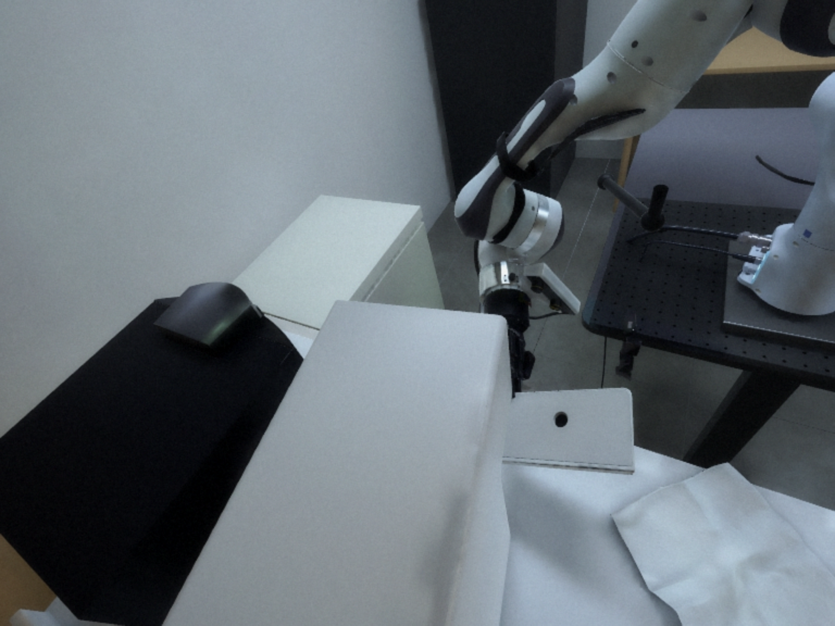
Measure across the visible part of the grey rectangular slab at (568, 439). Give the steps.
Physical size ~ 10.0 cm
Endpoints: (568, 390), (568, 469)
Size in the image = 469 - 390 = 79 px
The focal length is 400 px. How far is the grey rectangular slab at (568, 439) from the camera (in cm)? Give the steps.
Distance from the camera = focal length * physical size / size in the image = 400 * 10.0 / 79 = 50.6 cm
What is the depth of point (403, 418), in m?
0.306
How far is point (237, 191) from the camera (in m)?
1.312
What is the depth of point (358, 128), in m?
1.752
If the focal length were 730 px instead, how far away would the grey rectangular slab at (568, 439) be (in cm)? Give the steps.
Distance from the camera = focal length * physical size / size in the image = 730 * 10.0 / 79 = 92.4 cm
